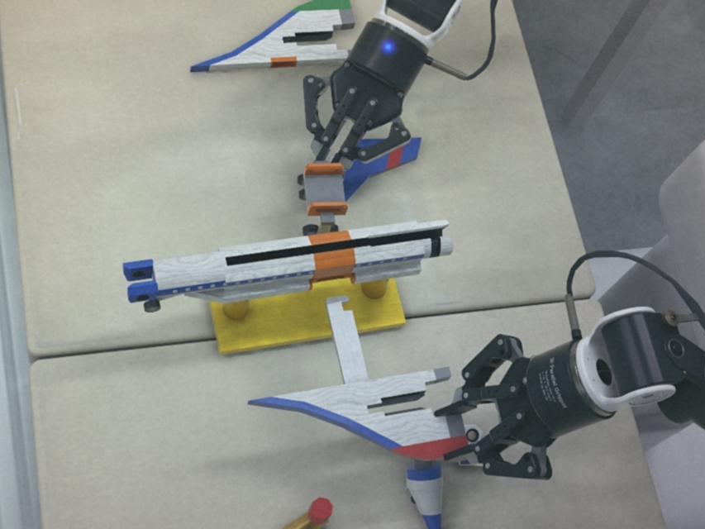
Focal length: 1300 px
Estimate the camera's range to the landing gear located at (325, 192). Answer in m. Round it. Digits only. 1.4
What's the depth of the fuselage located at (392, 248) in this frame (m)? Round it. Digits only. 1.3
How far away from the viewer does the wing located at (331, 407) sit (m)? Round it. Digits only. 1.2
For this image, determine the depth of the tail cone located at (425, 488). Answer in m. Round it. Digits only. 1.3
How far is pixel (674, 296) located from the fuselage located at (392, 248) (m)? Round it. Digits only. 0.5
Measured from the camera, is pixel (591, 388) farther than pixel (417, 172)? no
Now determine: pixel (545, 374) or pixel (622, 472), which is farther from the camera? pixel (622, 472)
